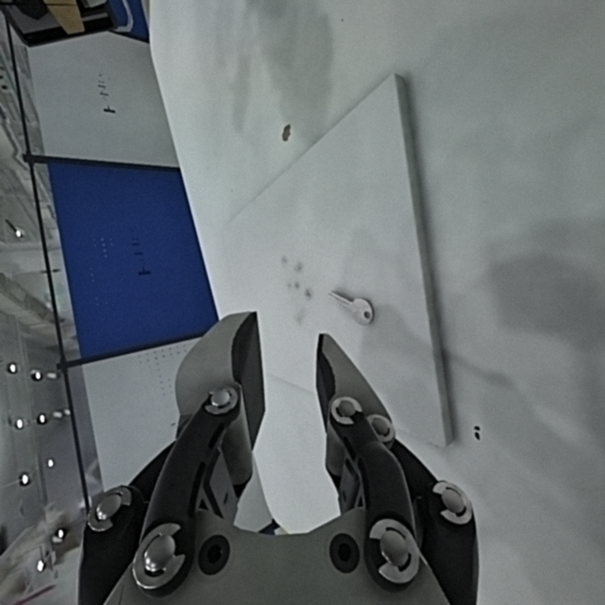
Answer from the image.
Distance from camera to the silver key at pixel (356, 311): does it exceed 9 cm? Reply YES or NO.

YES

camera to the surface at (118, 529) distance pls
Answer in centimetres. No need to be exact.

6 cm

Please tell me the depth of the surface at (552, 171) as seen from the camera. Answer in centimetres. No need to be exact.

10 cm

